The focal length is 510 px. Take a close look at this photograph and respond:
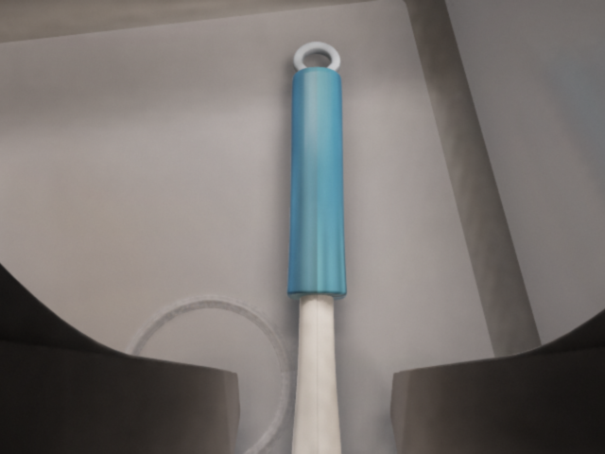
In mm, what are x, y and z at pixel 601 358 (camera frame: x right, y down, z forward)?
(21, 9, 36)

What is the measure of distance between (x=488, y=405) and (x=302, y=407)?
0.057m

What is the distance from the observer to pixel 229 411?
0.320 feet

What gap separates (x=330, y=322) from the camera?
0.113 meters

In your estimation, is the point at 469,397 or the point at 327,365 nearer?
the point at 469,397

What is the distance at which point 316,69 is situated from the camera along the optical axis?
13.2 centimetres

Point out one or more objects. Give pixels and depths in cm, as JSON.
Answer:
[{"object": "cooking utensil", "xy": [324, 213], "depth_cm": 11.9}]

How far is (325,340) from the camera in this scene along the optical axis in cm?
11.0

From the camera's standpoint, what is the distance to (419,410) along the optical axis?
0.279 ft

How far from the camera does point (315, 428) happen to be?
4.07 inches

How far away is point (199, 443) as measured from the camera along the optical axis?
0.249 feet

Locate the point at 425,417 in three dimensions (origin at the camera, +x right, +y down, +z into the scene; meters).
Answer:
(0.020, 0.030, 0.081)

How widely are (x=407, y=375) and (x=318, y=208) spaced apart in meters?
0.044

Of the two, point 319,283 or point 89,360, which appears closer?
point 89,360

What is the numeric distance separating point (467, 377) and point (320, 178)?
6.8cm

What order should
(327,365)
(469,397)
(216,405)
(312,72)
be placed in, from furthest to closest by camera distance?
1. (312,72)
2. (327,365)
3. (216,405)
4. (469,397)

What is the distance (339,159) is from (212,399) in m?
0.065

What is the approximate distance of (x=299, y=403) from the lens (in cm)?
10.7
